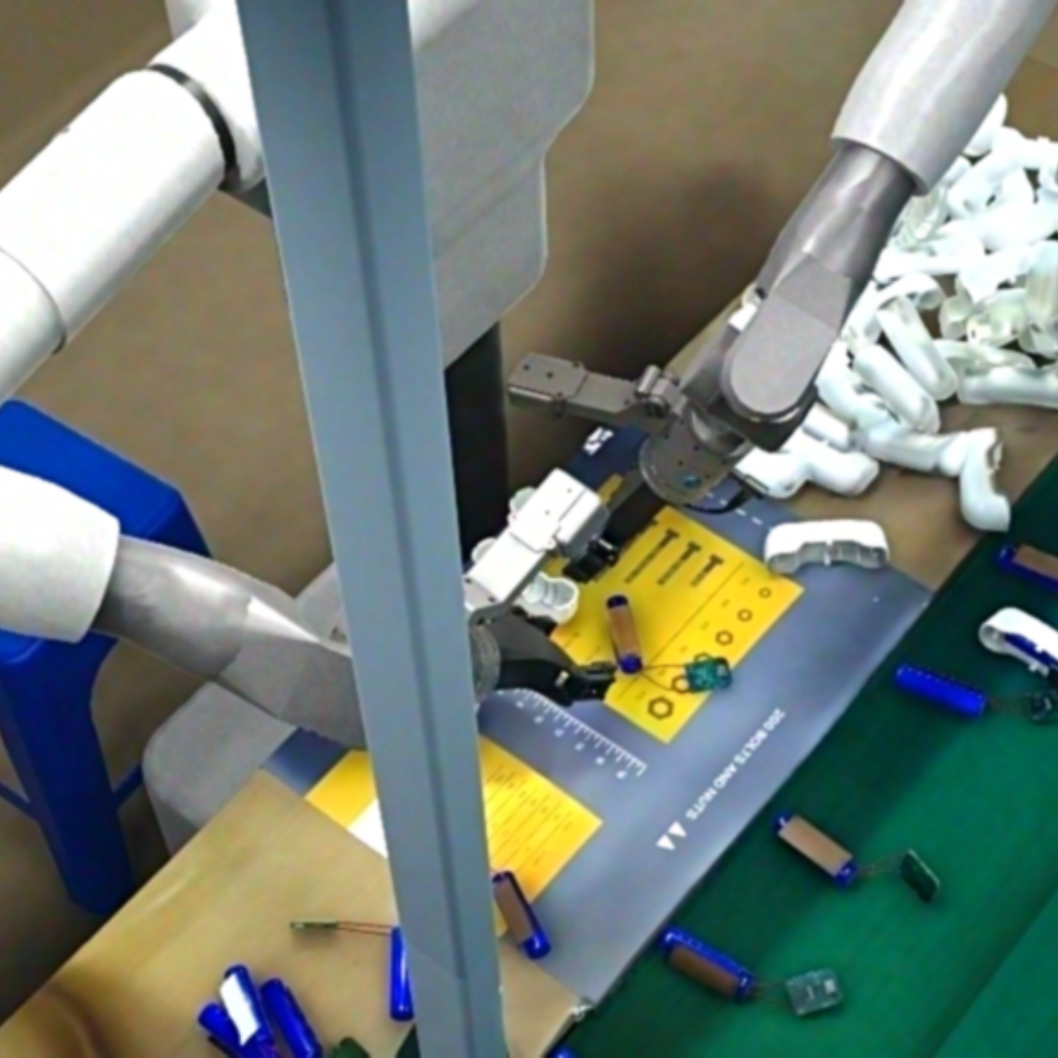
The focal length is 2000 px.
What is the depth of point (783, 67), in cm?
313.0
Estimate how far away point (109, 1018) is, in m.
1.443
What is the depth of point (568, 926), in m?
1.449
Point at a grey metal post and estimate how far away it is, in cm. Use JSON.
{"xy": [399, 619], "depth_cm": 88.8}
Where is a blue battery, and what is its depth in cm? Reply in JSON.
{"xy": [704, 963], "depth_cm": 140.8}
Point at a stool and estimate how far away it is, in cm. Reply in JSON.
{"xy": [41, 720], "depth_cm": 208.3}
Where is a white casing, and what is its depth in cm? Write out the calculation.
Position in the image: (836, 539)
Opposite edges: (764, 549), (885, 542)
Size in the image = √((885 - 764)² + (549 - 542)²) = 121 px
Physical size ≈ 9.5 cm
Depth = focal length × physical size / size in the image = 2000 × 9.5 / 121 = 157.0 cm
